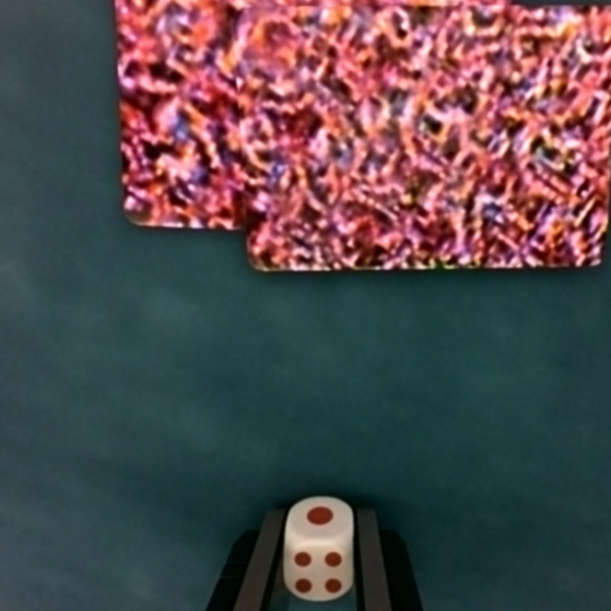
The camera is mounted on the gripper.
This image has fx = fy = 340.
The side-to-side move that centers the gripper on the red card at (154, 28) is 0.036 metres left.
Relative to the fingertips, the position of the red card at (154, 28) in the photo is higher.
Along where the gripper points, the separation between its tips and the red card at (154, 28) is 0.005 metres.
